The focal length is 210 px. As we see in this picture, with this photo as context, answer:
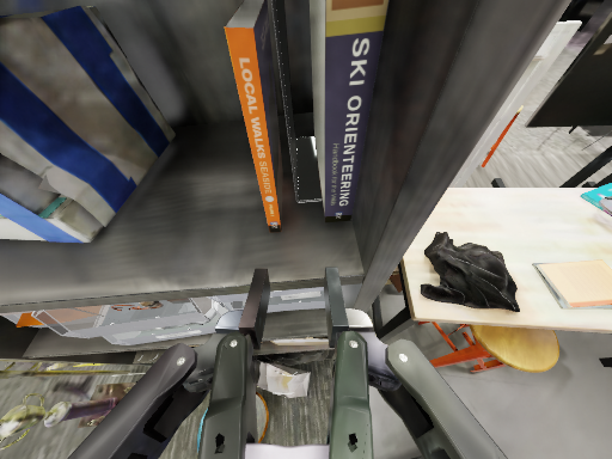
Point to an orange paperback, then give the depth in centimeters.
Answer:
[256,77], 12.2 centimeters

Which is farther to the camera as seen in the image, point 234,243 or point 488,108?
point 234,243

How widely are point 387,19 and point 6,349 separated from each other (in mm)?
1010

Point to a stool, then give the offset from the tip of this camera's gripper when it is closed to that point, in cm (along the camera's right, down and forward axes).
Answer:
(521, 344), offset (91.0, 45.5, 73.6)

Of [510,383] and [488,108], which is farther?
[510,383]

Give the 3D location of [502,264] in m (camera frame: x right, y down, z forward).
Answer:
(0.668, 0.120, 0.698)

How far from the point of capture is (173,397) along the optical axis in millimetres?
87

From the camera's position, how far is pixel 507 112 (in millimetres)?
1309

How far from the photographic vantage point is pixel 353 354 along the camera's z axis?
0.078m

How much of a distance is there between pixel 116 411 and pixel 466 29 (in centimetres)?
15.9

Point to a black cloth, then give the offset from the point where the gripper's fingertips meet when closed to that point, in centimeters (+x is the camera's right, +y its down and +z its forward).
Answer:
(472, 268), offset (55.5, 9.9, 55.2)

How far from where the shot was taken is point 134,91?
318 mm

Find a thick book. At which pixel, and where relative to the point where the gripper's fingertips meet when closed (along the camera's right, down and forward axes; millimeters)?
[338, 151], offset (33, -95, 47)

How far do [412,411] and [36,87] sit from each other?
1.340ft

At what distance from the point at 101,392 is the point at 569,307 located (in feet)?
6.805

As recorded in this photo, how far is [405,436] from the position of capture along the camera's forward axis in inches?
46.04

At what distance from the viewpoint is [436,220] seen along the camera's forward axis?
2.800 ft

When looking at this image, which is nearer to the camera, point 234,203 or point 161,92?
point 234,203

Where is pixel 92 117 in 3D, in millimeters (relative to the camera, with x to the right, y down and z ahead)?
(-273, -143, 263)

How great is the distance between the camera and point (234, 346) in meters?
0.081

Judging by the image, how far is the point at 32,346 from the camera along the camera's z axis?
0.569 metres
